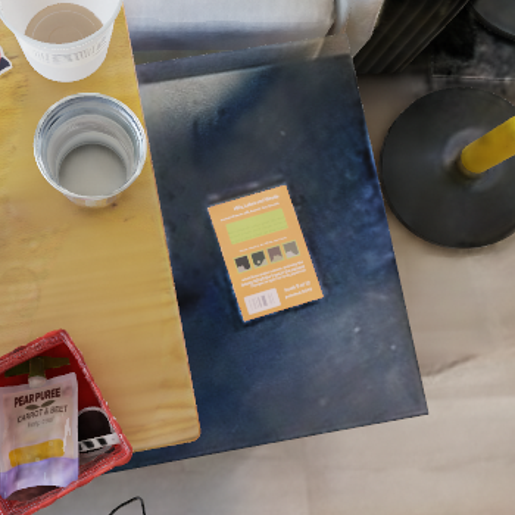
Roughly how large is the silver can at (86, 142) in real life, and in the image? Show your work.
True size: about 9.8 cm
Edges: (51, 107), (129, 185)
Size in the image = sqrt((129 - 51)^2 + (185 - 107)^2) = 110 px
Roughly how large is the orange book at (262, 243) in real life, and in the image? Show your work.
True size: about 19.1 cm
Edges: (247, 195), (283, 308)
Size in the image = sqrt((283 - 247)^2 + (308 - 195)^2) = 119 px
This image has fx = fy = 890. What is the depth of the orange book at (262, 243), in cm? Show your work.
Distance from the camera = focal length * true size / size in the image = 890 * 19.1 / 119 = 142.8 cm
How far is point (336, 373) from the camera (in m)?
1.416
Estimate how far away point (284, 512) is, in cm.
176.6
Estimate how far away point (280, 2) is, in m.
1.572
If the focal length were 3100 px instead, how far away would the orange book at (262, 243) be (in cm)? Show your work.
Distance from the camera = focal length * true size / size in the image = 3100 * 19.1 / 119 = 497.6 cm
